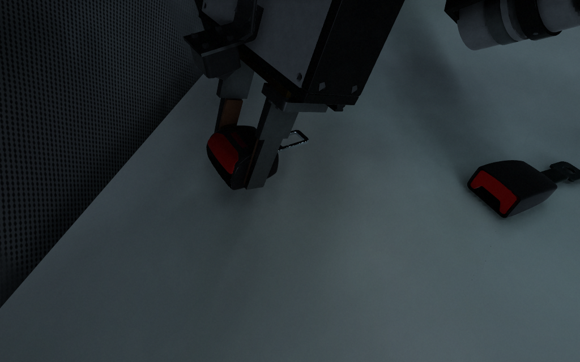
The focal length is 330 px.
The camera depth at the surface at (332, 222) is 0.294 m.
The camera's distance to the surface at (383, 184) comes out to 0.338 m.
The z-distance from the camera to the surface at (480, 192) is 0.340 m.
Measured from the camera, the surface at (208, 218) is 0.281 m away.
